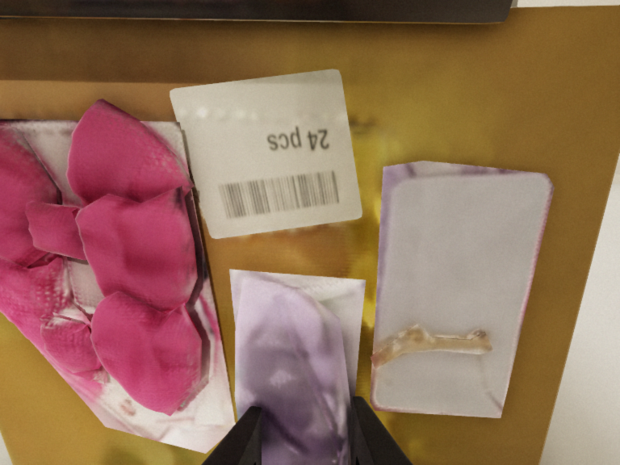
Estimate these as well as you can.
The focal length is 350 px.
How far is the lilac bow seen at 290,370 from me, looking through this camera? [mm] It's roughly 95 mm from the lens.
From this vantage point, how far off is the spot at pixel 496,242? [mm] Close to 114 mm.
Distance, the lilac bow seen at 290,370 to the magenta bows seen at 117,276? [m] roughly 0.057 m
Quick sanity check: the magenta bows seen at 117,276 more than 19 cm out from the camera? No.
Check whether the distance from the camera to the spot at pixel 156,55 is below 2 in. No.
